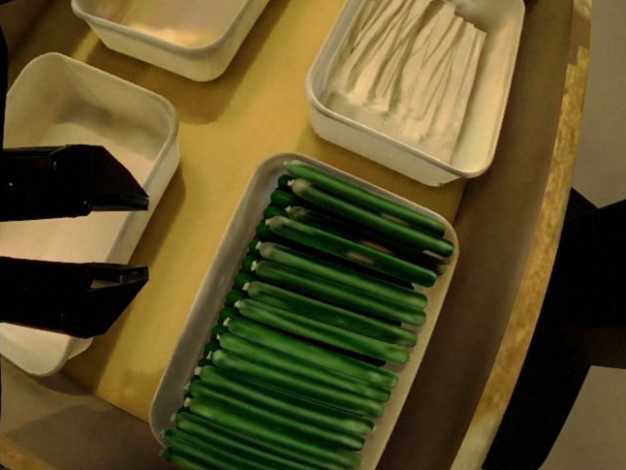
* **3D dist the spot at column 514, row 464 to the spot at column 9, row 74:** 95 cm
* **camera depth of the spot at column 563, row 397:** 69 cm
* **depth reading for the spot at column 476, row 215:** 33 cm
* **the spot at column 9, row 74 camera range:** 35 cm
